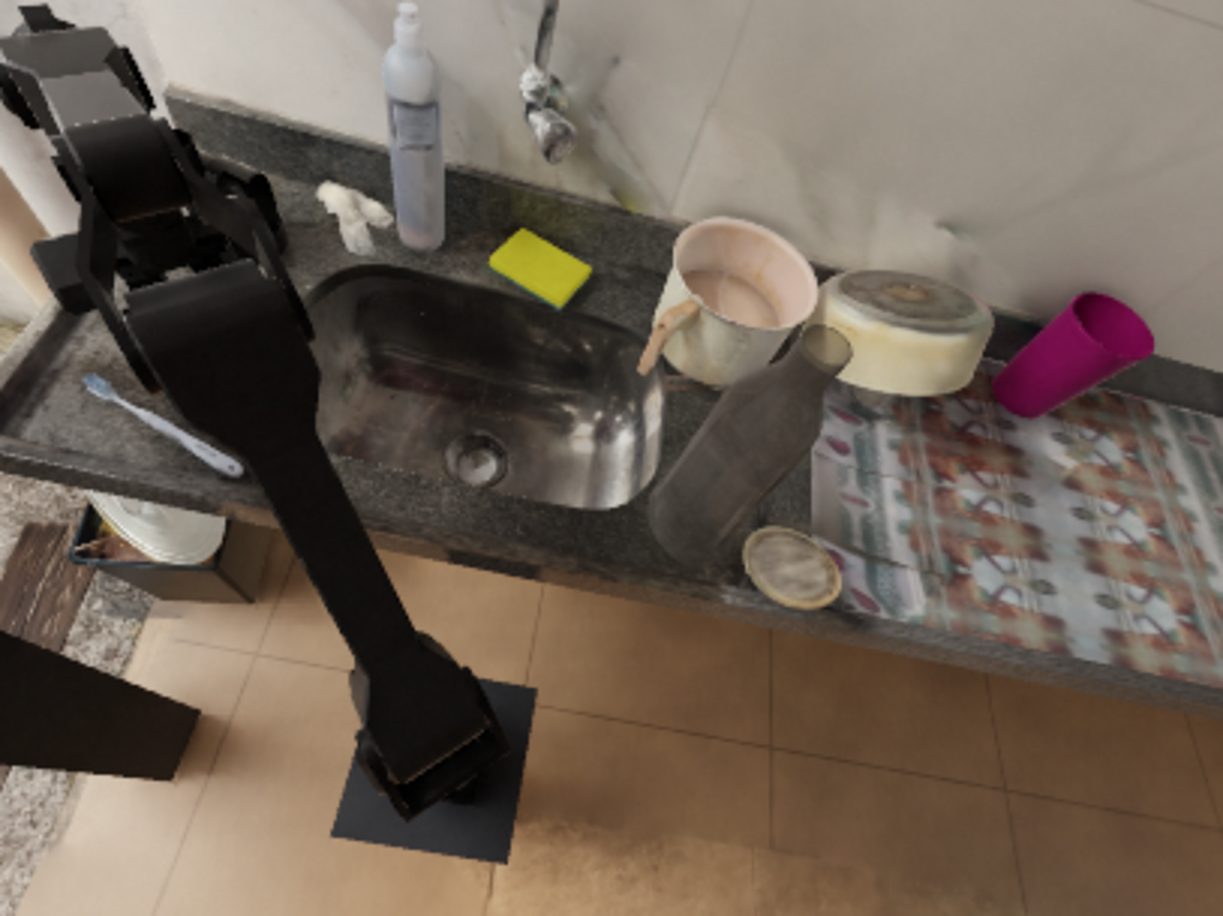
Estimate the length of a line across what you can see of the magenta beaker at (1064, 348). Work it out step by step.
Actual size ≈ 9.5 cm
Edge pixels: (1049, 321), (1087, 389)
Size in the image = √((1087 − 1049)² + (389 − 321)²) = 78 px
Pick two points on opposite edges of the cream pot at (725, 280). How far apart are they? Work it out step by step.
Actual size ≈ 19.2 cm
Edge pixels: (712, 384), (760, 225)
Size in the image = √((760 − 712)² + (384 − 225)²) = 166 px
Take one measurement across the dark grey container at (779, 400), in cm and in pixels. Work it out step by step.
Actual size ≈ 7.7 cm
Edge pixels: (712, 408), (789, 471)
Size in the image = √((789 − 712)² + (471 − 408)²) = 99 px
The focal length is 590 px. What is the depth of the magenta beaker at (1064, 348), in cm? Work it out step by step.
Distance = focal length × actual size / size in the image = 590 × 9.5 / 78 = 71.9 cm
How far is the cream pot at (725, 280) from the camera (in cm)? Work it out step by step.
Distance = focal length × actual size / size in the image = 590 × 19.2 / 166 = 68.2 cm
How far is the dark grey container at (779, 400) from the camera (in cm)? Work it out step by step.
Distance = focal length × actual size / size in the image = 590 × 7.7 / 99 = 45.9 cm
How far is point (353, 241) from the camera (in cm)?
71.8
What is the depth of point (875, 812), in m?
1.36
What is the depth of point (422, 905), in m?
1.15
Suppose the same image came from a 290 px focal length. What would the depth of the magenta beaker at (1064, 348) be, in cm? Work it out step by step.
Distance = focal length × actual size / size in the image = 290 × 9.5 / 78 = 35.3 cm
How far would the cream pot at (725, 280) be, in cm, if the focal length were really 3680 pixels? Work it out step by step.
Distance = focal length × actual size / size in the image = 3680 × 19.2 / 166 = 425.6 cm
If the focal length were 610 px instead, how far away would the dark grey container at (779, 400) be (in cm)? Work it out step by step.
Distance = focal length × actual size / size in the image = 610 × 7.7 / 99 = 47.4 cm
